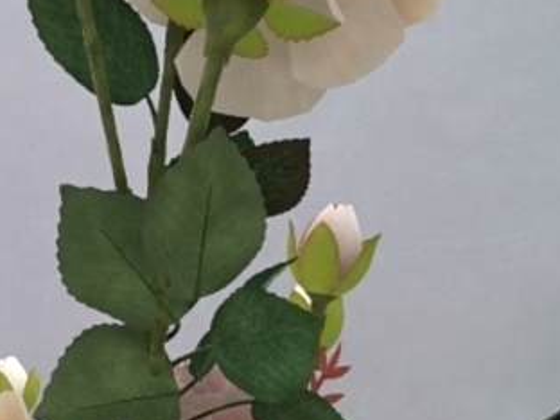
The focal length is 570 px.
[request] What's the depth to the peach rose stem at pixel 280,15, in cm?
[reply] 11.5
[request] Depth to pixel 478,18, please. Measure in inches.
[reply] 24.0
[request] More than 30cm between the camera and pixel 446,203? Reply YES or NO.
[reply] YES
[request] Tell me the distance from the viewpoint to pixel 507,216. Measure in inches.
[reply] 21.4
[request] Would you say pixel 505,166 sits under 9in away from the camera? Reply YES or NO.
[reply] NO
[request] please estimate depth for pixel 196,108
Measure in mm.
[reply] 113
